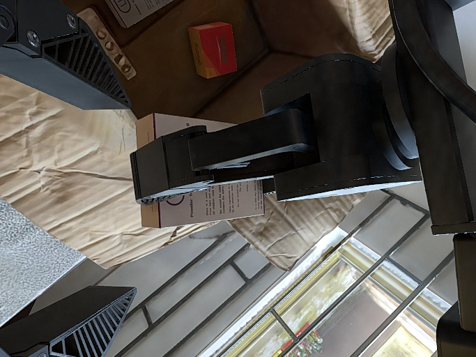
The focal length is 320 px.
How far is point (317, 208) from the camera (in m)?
0.42
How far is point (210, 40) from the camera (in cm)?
46.2
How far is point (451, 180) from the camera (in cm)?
11.3
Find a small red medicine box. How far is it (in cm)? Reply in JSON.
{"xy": [212, 52], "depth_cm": 47.1}
